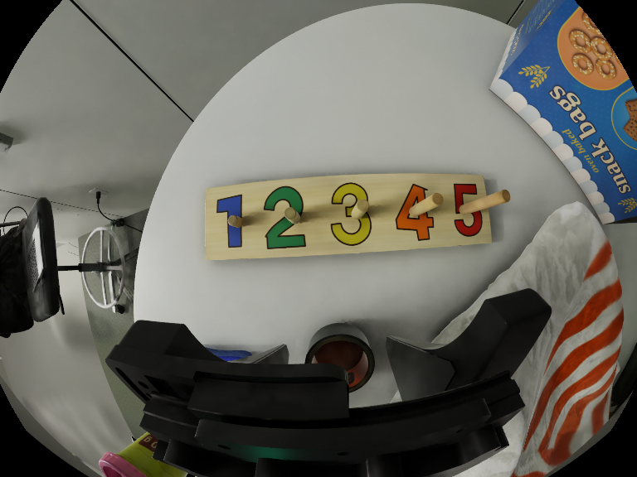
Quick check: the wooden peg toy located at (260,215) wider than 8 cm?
no
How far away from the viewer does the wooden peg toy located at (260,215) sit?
The camera is 163 mm from the wooden peg toy located at (260,215).
